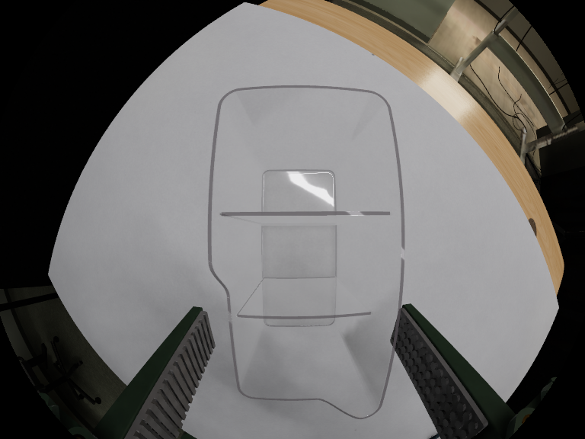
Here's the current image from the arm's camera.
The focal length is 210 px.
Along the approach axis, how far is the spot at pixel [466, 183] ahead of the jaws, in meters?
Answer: 0.080 meters.
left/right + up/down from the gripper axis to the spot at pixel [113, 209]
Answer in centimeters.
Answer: Left: 18.8 centimeters, up: 4.6 centimeters.
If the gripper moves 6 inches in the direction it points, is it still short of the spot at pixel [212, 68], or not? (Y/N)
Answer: N.
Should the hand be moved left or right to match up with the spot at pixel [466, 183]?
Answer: Right.
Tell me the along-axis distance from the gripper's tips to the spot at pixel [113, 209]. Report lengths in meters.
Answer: 0.074 meters.
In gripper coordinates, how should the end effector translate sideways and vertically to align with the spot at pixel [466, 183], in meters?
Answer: Right: 0.173 meters, up: 0.072 meters.
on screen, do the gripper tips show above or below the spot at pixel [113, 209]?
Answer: Below.
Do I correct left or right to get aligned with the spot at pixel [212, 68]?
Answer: Left.
